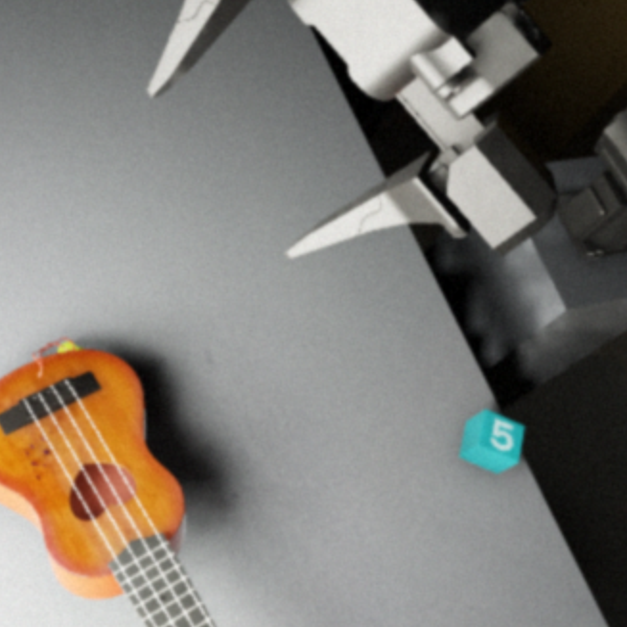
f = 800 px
Prompt: For this photo, is the orange brown guitar at column 96, row 510 or the point at column 269, row 96 closer to the camera?
Response: It looks like the orange brown guitar at column 96, row 510 is nearer.

Prompt: Nearer to camera: the point at column 123, row 558, or the teal cube at column 489, row 449?
Response: The point at column 123, row 558 is nearer the lens.

Prompt: What's the 3D distance the orange brown guitar at column 96, row 510 to the teal cube at column 489, row 449?
Response: It's about 265mm.

Prompt: what depth is the point at column 342, row 169 at
Response: Looks like 675mm.

Prompt: What's the camera's distance to the point at column 541, row 208?
Response: Roughly 288mm from the viewpoint.

